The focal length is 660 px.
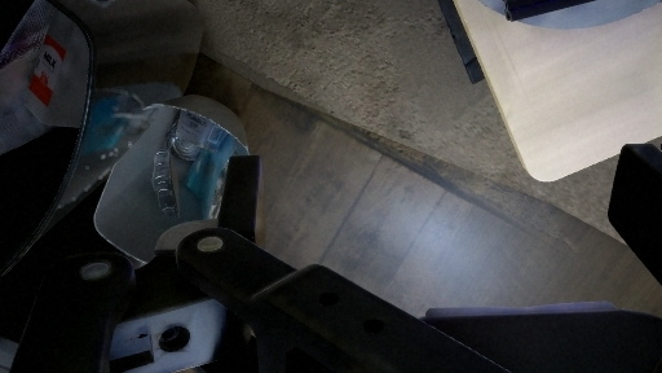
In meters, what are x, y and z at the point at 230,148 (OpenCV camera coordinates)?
(-0.181, -0.069, 1.202)

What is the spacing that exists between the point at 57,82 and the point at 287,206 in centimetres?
54.4

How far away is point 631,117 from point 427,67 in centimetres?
75.2

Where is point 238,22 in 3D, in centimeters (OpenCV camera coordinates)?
(-18.5, -32.8, 133.0)

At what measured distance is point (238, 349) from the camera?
12.0 centimetres

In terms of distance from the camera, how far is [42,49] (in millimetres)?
1093

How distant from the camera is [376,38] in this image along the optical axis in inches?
51.96

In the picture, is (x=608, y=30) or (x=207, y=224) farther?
(x=608, y=30)

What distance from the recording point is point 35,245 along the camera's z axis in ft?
3.638

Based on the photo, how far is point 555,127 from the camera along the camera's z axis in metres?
0.609

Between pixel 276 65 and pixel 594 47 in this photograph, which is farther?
pixel 276 65

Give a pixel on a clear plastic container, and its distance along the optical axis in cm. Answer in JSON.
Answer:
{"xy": [162, 184], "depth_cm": 130.3}

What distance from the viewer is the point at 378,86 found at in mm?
1347

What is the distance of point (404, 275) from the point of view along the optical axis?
57.43 inches

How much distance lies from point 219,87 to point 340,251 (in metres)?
0.437

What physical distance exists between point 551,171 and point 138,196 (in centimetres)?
87.6

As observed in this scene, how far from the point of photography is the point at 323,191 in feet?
4.653

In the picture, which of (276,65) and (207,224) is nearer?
(207,224)
